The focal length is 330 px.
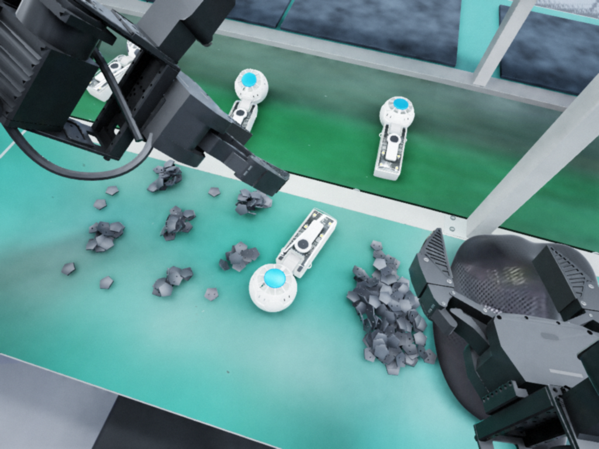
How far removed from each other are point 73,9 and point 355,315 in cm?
42.9

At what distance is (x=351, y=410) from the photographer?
411mm

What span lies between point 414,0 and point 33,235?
3.229 feet

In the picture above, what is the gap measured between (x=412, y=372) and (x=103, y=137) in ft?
1.456

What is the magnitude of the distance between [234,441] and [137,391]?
0.410m

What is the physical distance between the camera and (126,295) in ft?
1.532

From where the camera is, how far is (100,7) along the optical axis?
0.226m

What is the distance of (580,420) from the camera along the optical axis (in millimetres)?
177

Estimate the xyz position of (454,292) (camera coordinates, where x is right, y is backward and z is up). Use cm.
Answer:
(13.3, -28.5, -5.8)

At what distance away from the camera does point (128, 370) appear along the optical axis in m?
0.422

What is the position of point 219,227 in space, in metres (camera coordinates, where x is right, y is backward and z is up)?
(-0.127, -0.525, -0.005)

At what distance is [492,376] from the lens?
0.248 m

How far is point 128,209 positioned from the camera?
53.4 cm

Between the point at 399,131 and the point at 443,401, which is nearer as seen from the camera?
the point at 443,401

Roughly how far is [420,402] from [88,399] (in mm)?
1057

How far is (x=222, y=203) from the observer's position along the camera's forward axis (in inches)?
21.52

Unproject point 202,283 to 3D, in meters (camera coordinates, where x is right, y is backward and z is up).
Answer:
(-0.140, -0.480, -0.085)

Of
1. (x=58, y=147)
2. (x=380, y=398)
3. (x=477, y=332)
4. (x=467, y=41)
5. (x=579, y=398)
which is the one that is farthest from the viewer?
(x=467, y=41)

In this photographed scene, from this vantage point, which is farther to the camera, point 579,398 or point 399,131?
point 399,131

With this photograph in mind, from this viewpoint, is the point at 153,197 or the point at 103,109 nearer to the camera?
the point at 103,109

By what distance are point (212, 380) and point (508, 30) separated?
2.556 feet

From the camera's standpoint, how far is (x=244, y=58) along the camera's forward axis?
0.746m

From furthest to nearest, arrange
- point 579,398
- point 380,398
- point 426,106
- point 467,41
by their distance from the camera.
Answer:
1. point 467,41
2. point 426,106
3. point 380,398
4. point 579,398
